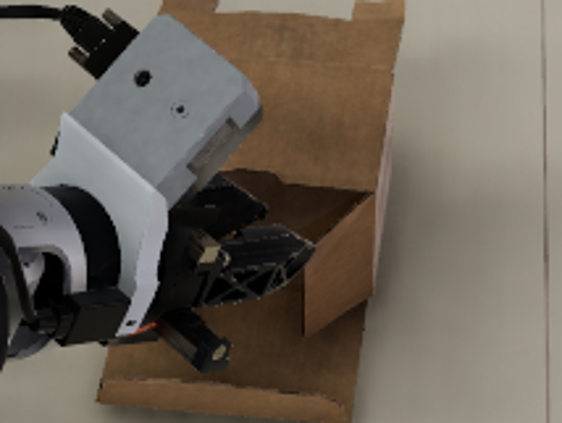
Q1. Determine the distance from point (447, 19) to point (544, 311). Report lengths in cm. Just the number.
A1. 16.8

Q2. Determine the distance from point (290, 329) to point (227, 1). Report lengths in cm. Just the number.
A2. 19.0

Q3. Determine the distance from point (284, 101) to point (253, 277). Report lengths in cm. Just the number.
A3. 12.6

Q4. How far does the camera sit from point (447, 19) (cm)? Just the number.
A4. 130.1

